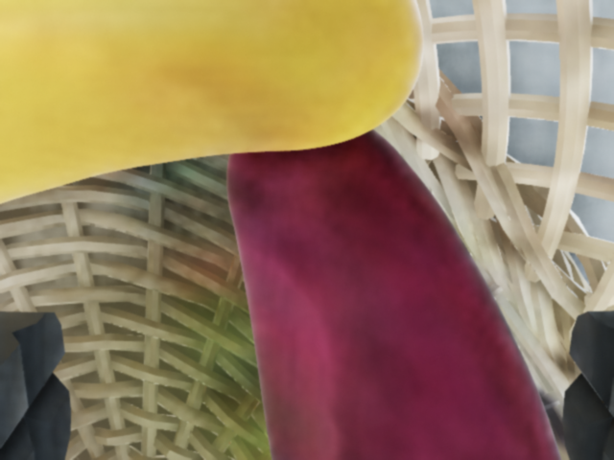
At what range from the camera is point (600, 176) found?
0.364 feet

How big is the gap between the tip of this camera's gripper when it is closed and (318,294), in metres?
0.022

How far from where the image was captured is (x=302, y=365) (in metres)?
0.105

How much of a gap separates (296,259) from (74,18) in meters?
0.043

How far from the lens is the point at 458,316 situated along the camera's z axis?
104 mm

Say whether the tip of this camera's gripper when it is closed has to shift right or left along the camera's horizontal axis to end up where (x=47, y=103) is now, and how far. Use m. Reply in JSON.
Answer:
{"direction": "left", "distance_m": 0.030}

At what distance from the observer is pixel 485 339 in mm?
106

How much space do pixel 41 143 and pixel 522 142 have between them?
3.65 inches

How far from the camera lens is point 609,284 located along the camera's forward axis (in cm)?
11.9

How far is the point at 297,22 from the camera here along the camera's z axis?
0.076 meters

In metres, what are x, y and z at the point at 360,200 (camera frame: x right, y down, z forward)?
(0.007, -0.004, 0.101)

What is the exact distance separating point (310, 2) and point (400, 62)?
0.013 meters

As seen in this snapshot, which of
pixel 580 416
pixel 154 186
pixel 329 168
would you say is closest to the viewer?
pixel 580 416

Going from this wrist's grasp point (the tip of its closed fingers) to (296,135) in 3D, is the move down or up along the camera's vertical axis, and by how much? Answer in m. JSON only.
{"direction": "up", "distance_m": 0.026}

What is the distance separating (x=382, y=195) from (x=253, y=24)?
0.034 meters

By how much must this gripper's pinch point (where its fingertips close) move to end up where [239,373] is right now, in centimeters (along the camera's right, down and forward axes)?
(-1.4, 1.2, 5.9)

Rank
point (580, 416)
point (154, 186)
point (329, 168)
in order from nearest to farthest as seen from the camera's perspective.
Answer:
point (580, 416), point (329, 168), point (154, 186)

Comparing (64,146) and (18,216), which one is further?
(18,216)

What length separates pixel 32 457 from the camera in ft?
0.227

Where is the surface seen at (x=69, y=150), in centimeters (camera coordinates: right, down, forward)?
(-2.8, -0.9, 8.7)

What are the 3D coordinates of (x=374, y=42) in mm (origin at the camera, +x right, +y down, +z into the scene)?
(7, -20, 79)

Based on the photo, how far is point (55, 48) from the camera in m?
0.079

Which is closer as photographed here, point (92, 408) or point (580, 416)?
point (580, 416)

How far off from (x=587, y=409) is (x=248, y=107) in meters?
0.048

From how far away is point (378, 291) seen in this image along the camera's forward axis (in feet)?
0.329

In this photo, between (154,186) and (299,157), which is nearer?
(299,157)
